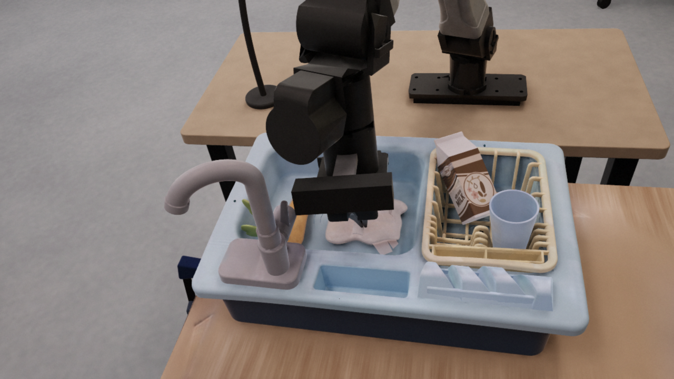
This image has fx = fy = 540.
- Which is farther away in this picture, the blue cup near (x=509, y=233) or the gray toy faucet spout near (x=257, y=191)?
- the blue cup
- What is the depth value of point (x=233, y=261)?
- 56.5cm
- Tell me the distance from the viewpoint to the yellow dish rack near (x=528, y=260).
- 55.9cm
- How much extra depth does point (x=395, y=123) have over point (x=380, y=16)?
- 44.6cm
- What depth does the camera see point (x=562, y=233) at?
- 56.2cm
- Range to point (x=290, y=256)?
- 56.2cm
- What is the Euclidean distance between the gray toy faucet spout near (x=257, y=191) and point (x=562, y=233)?
- 32.1cm
